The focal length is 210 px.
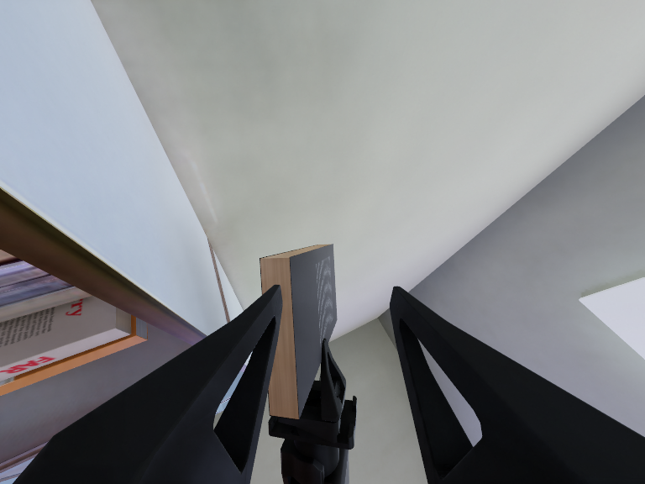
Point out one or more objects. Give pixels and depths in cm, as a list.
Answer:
- orange book (44,372): 20.9 cm
- shelf book (65,293): 20.3 cm

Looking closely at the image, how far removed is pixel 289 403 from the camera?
0.179 meters

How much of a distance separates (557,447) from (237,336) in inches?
2.66

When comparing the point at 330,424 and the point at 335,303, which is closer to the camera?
the point at 330,424

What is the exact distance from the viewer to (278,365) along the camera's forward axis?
17.9 centimetres

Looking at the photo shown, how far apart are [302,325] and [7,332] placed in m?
0.269

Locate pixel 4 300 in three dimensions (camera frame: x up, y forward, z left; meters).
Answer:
(-0.049, 0.180, 0.267)

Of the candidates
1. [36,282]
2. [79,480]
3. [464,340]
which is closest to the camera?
[79,480]

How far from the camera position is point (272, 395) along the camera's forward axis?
182 mm

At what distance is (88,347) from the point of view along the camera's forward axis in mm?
214

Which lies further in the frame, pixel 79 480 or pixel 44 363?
pixel 44 363

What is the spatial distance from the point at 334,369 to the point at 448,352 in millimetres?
261

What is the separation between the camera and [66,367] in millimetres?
219

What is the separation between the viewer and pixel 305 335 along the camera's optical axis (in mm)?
202

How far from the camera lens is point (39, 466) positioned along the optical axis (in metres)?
0.031

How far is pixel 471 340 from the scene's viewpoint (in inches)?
2.37

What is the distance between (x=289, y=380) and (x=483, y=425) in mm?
163

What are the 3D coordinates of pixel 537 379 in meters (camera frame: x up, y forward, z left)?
(-0.030, 0.047, -0.047)
